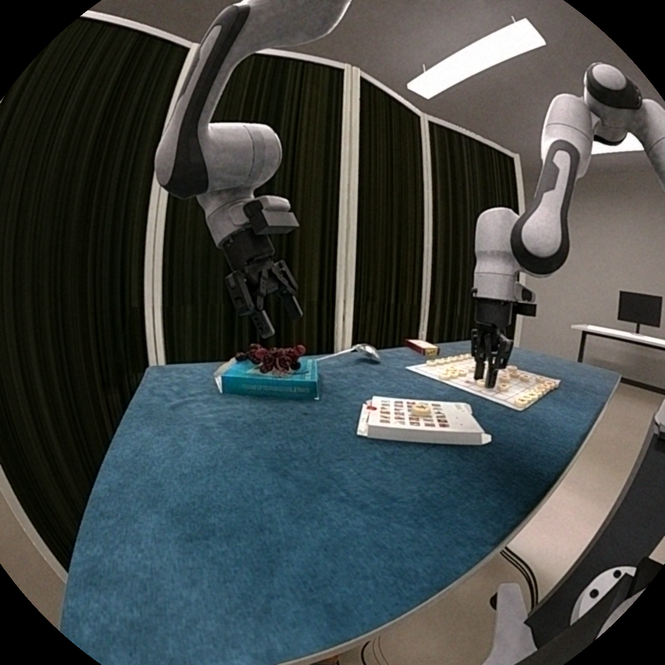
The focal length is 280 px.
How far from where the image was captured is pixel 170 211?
1.953ft

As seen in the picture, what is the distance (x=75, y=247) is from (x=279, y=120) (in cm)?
64.5

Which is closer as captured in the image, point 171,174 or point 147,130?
point 171,174

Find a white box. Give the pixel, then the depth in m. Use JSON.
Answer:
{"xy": [427, 428], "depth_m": 0.314}

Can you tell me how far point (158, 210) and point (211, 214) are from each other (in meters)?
0.36

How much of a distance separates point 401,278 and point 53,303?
104.0 cm

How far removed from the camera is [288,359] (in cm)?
45.2

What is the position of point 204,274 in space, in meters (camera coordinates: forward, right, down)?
(0.660, -0.330, -0.151)

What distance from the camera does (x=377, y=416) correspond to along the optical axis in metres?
0.35

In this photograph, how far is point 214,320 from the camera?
27.13 inches

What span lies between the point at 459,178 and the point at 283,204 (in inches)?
40.53

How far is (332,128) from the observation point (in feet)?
2.29

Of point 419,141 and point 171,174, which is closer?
point 171,174

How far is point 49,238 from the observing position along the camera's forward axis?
0.36 m

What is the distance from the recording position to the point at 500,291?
0.44 m

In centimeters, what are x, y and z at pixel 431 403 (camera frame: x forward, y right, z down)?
(38.9, 14.8, 10.6)

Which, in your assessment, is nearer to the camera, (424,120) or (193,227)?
(193,227)

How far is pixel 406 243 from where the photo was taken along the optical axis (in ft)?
3.12
